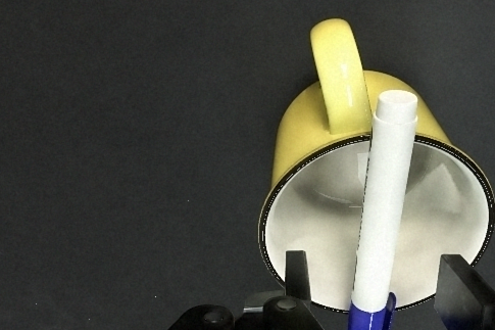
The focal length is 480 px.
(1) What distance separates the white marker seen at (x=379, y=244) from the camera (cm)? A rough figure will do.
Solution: 18 centimeters.
